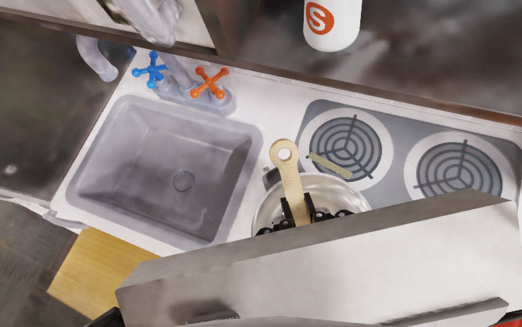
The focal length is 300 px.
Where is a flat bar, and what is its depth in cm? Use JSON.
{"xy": [348, 176], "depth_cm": 36.6}
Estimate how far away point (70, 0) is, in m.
0.212
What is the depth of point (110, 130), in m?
0.456
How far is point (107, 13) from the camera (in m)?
0.212
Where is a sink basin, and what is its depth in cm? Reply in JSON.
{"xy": [157, 146], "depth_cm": 51.4}
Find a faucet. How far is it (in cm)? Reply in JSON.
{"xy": [92, 53], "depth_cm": 31.7}
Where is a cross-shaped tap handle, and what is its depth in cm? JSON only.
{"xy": [219, 93], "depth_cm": 36.9}
